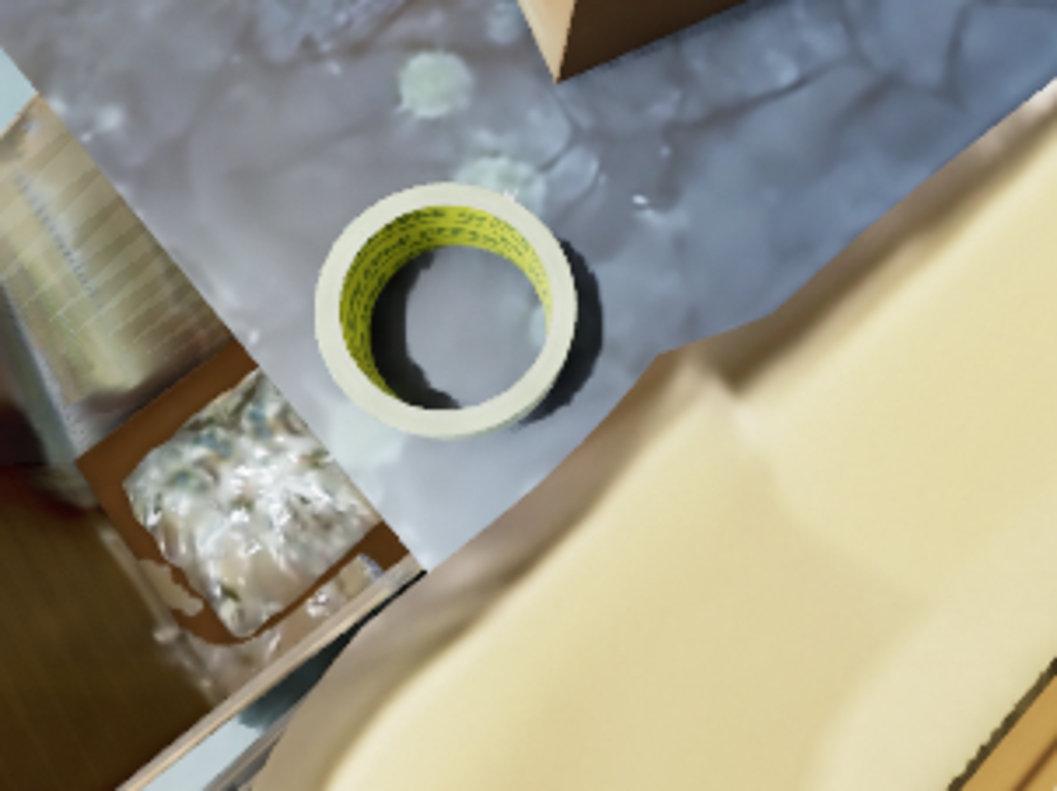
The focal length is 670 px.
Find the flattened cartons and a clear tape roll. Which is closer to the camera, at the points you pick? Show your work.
Flattened cartons: pixel (915, 411), depth ≈ 12.6 cm
Clear tape roll: pixel (341, 299), depth ≈ 24.4 cm
Compare the depths: 12.6 < 24.4
Closer: flattened cartons
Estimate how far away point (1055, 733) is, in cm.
9.4
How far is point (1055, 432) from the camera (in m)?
0.120
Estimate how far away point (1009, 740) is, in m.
0.098
